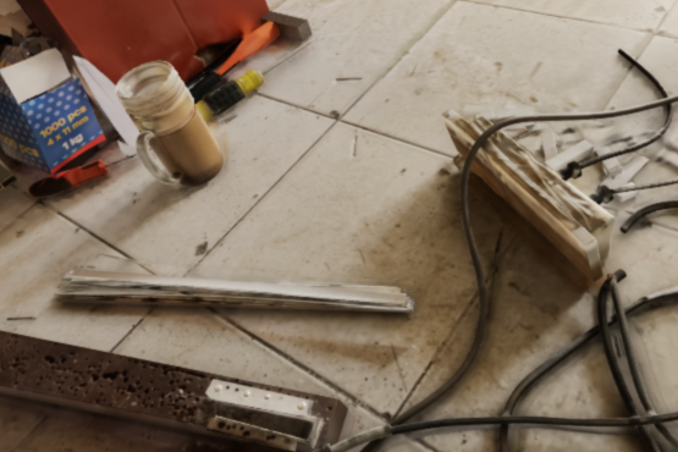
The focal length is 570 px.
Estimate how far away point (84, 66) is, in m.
0.746
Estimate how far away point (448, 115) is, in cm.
61.5
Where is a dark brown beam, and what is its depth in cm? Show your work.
Pixel: (288, 408)
Endpoints: (96, 412), (109, 351)
Apparent size = √((109 − 96)² + (412 − 351)²) = 62 px
Physical size ≈ 5.7 cm
Distance from the camera = focal length × physical size / apparent size = 570 × 5.7 / 62 = 52.4 cm
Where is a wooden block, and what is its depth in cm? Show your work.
Pixel: (545, 211)
Endpoints: (530, 223), (580, 168)
Apparent size = √((580 − 530)² + (223 − 168)²) = 74 px
Physical size ≈ 7.3 cm
Distance from the camera = focal length × physical size / apparent size = 570 × 7.3 / 74 = 56.2 cm
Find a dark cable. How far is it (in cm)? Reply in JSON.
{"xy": [451, 381], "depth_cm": 49.7}
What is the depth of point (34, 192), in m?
0.774
